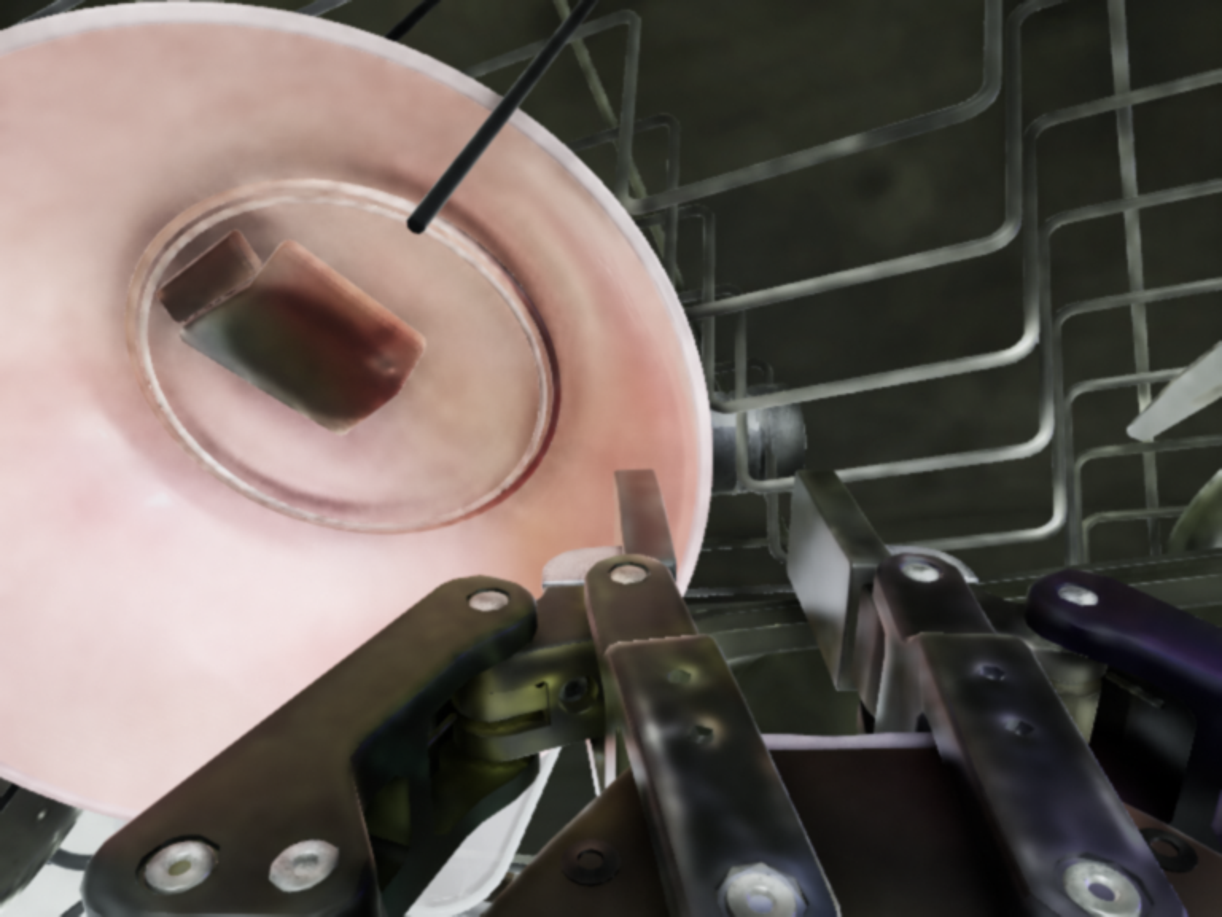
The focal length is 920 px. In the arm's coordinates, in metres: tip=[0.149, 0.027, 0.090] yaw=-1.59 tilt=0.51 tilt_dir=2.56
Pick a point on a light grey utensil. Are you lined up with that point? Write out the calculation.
Light grey utensil: at (1195, 395)
Where the gripper would land: (806, 170)
Gap right in the picture ≈ 0.096 m
Gap up in the picture ≈ -0.008 m
Picture right, in the arm's axes = (cos(yaw), sin(yaw)) = (cos(-1.59), sin(-1.59)) = (-0.019, -1.000)
Picture up, in the arm's axes = (-sin(yaw), cos(yaw)) = (1.000, -0.019)
Move = gap right × picture right + gap up × picture up = 0.096 × (-0.019, -1.000) + (-0.008) × (1.000, -0.019) = (-0.010, -0.096) m
Target = tip + move = (0.149, 0.027) + (-0.010, -0.096) = (0.139, -0.069) m
Length of the move = √((-0.010)² + (-0.096)²) = 0.097 m
Lined up (within 0.02 m)? 0.097 ≥ 0.02, so no
